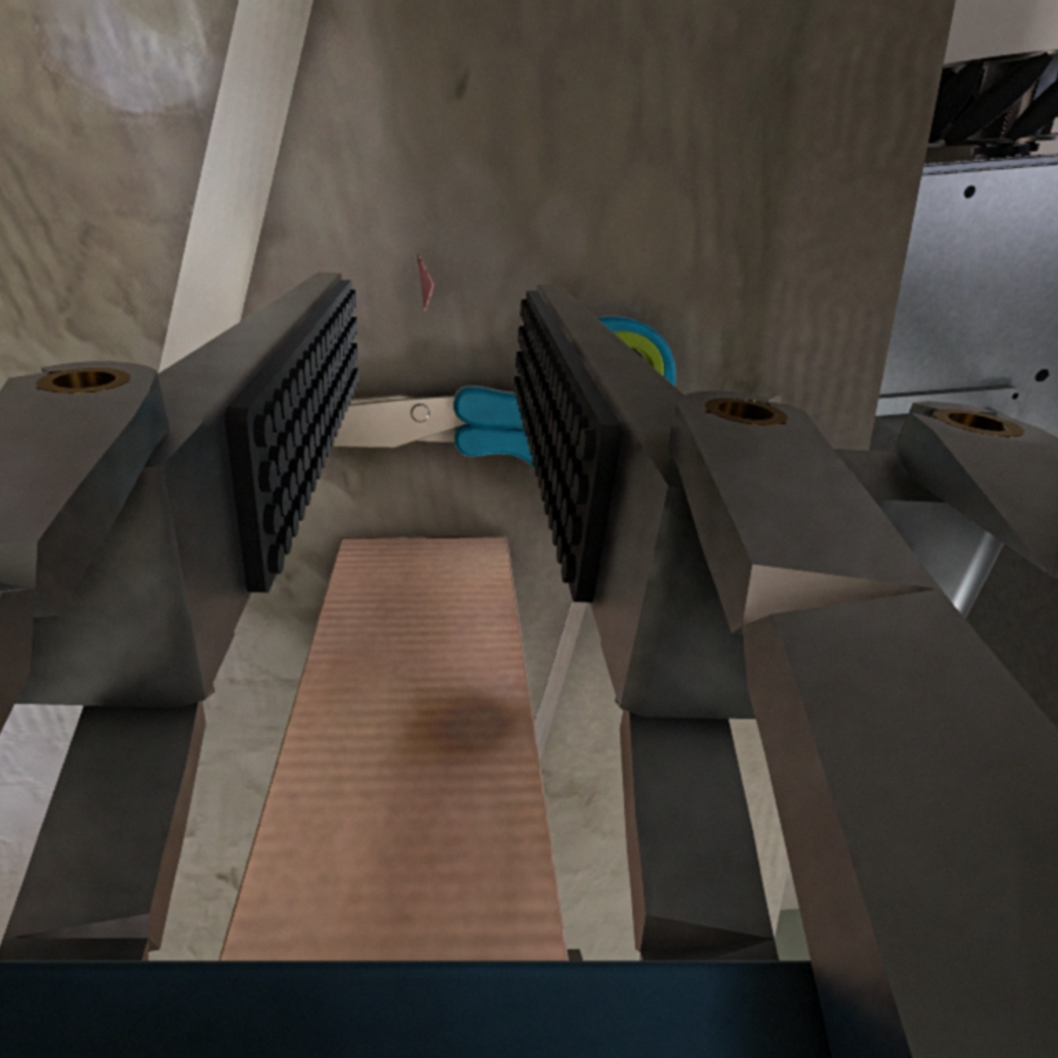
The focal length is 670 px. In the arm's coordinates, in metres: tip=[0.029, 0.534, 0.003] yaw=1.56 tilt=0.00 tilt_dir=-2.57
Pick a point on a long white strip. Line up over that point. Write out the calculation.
Long white strip: pixel (250, 146)
Going straight down, the gripper lands at: (442, 285)
Offset right in the picture ≈ -0.047 m
Offset up in the picture ≈ 0.030 m
Picture right, in the arm's axes = (cos(yaw), sin(yaw)) = (cos(1.56), sin(1.56)) = (0.011, 1.000)
Picture up, in the arm's axes = (-sin(yaw), cos(yaw)) = (-1.000, 0.011)
Move = offset right * picture right + offset up * picture up = -0.047 * (0.011, 1.000) + 0.030 * (-1.000, 0.011) = (-0.031, -0.047) m
New position = tip + move = (0.029, 0.534) + (-0.031, -0.047) = (-0.002, 0.487) m
Distance to move = sqrt((-0.031)^2 + (-0.047)^2) = 0.056 m
Lined up before the move (within 0.02 m)? 0.056 >= 0.02, so no
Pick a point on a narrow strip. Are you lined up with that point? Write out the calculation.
Narrow strip: pixel (553, 688)
Going straight down, the gripper lands at: (442, 285)
Offset right in the picture ≈ 0.047 m
Offset up in the picture ≈ -0.142 m
Picture right, in the arm's axes = (cos(yaw), sin(yaw)) = (cos(1.56), sin(1.56)) = (0.011, 1.000)
Picture up, in the arm's axes = (-sin(yaw), cos(yaw)) = (-1.000, 0.011)
Move = offset right * picture right + offset up * picture up = 0.047 * (0.011, 1.000) + (-0.142) * (-1.000, 0.011) = (0.143, 0.045) m
New position = tip + move = (0.029, 0.534) + (0.143, 0.045) = (0.172, 0.579) m
Distance to move = sqrt(0.143^2 + 0.045^2) = 0.150 m
Lined up (within 0.02 m)? 0.150 >= 0.02, so no
